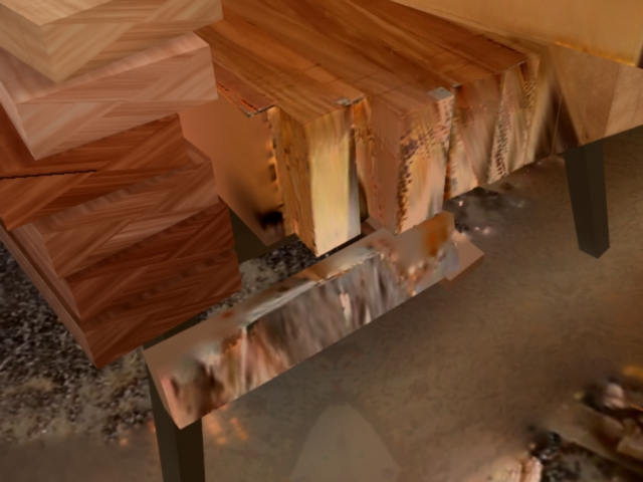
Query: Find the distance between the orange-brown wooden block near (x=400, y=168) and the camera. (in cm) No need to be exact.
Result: 34
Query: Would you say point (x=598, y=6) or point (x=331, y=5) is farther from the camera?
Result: point (x=331, y=5)
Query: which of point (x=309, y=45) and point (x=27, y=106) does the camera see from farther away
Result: point (x=309, y=45)
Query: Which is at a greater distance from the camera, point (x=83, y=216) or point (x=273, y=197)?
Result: point (x=273, y=197)
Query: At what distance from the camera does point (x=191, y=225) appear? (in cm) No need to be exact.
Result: 31
